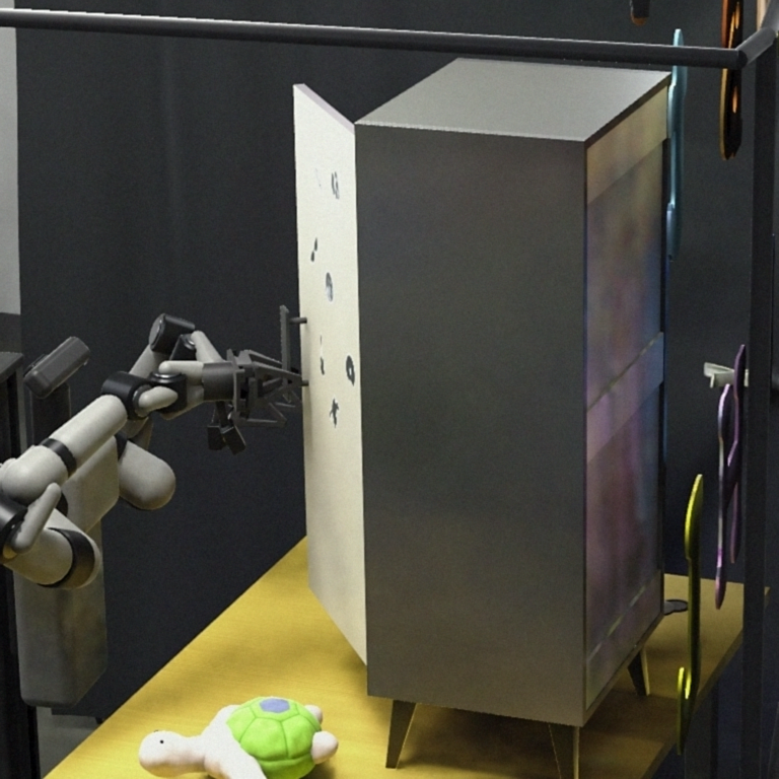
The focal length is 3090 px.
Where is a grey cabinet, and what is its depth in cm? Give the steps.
Pixel: (546, 556)
Endpoints: (468, 709), (477, 58)
Size in the image = sqrt((477 - 468)^2 + (709 - 58)^2) = 651 px
True size ≈ 90.7 cm
Distance from the camera = focal length * true size / size in the image = 3090 * 90.7 / 651 = 430.5 cm
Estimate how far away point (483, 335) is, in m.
4.11
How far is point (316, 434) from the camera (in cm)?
452.7
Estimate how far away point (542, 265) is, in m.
4.04
